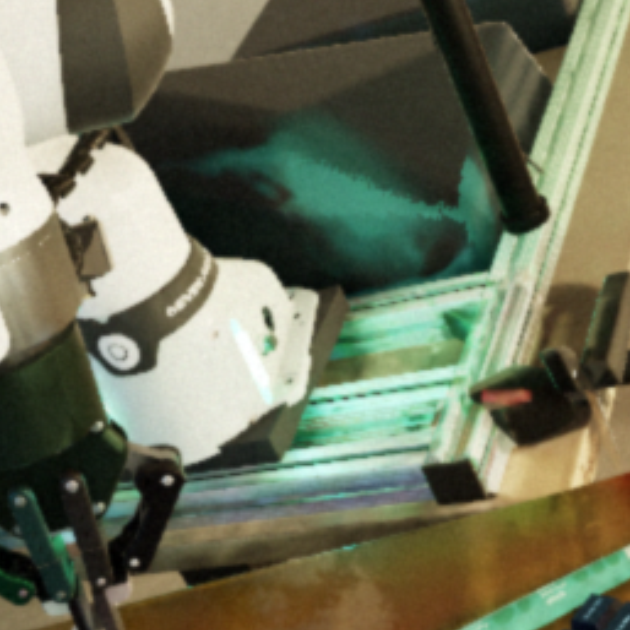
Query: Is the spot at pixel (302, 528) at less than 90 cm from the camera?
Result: No.
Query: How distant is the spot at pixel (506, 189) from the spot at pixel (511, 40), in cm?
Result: Roughly 28.5 cm.
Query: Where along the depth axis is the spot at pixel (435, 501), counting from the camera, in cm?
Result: Roughly 113.7 cm.
